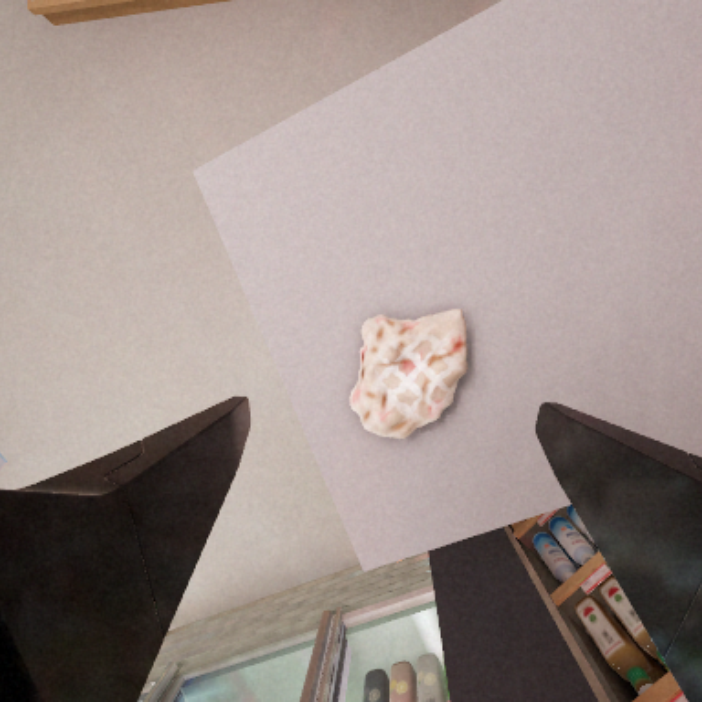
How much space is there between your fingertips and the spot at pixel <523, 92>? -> 31.6 centimetres
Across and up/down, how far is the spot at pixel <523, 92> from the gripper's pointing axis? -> right 12.1 centimetres, up 15.1 centimetres
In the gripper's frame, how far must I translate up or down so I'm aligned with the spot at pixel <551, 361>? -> down 5.4 centimetres
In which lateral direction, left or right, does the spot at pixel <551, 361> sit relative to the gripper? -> right
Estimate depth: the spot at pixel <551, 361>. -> 29.5 centimetres
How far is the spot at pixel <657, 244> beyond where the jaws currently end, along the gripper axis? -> 20.3 centimetres
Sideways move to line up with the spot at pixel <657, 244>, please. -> right 22.3 centimetres
